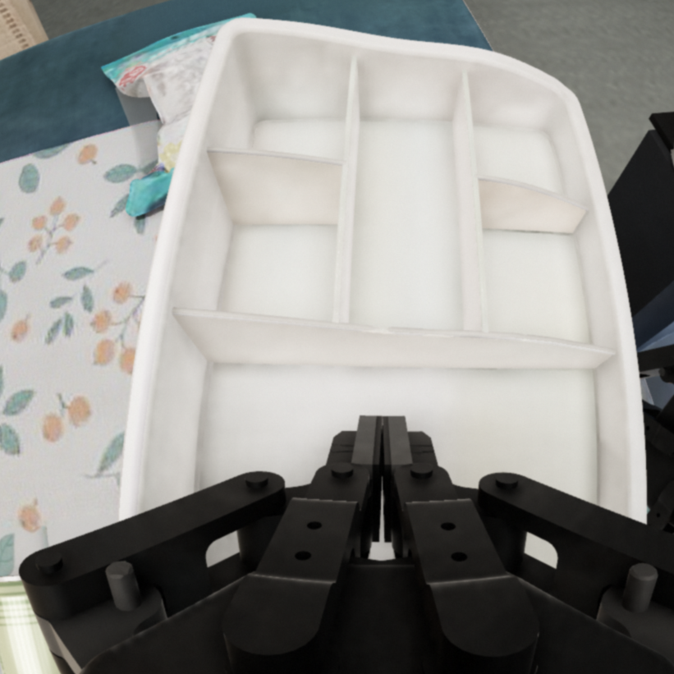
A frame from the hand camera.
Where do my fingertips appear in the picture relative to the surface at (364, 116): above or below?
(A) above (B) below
B
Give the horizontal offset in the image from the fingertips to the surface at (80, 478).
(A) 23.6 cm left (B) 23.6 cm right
A
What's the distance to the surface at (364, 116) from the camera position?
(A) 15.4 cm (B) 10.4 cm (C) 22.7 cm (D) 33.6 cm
C
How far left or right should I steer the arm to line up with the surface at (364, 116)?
0.8 cm left
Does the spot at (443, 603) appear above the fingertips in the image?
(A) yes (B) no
B
